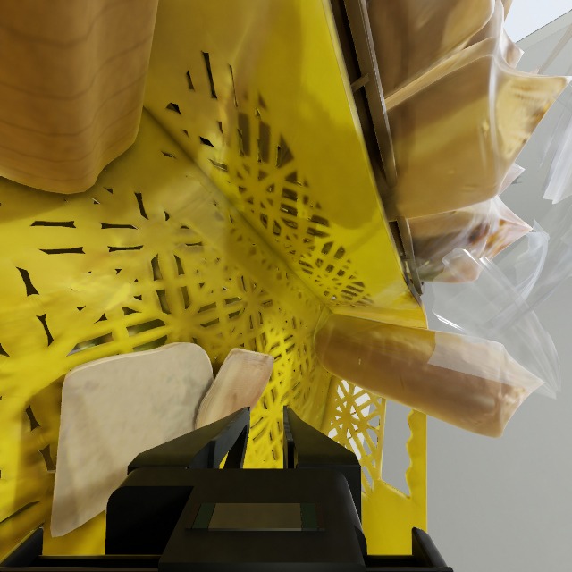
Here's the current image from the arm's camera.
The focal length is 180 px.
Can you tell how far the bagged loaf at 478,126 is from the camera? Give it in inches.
4.7 inches
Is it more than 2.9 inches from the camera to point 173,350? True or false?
true
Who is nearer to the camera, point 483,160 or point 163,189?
point 483,160
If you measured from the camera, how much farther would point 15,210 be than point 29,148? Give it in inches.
1.2 inches
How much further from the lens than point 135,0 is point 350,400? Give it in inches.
11.1 inches
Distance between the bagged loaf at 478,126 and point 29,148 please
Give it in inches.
9.9 inches
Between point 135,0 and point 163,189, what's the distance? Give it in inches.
4.6 inches
